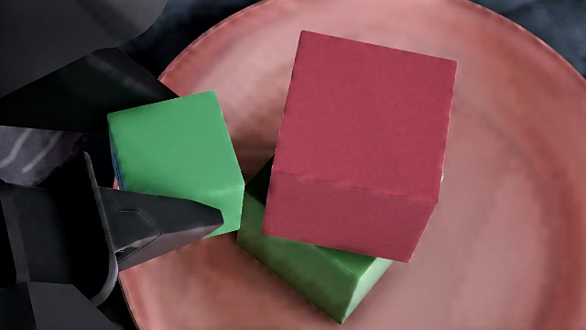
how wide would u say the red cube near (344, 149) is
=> ~1.9 in
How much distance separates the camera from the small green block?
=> ~11.6 in
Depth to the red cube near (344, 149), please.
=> ~13.6 in
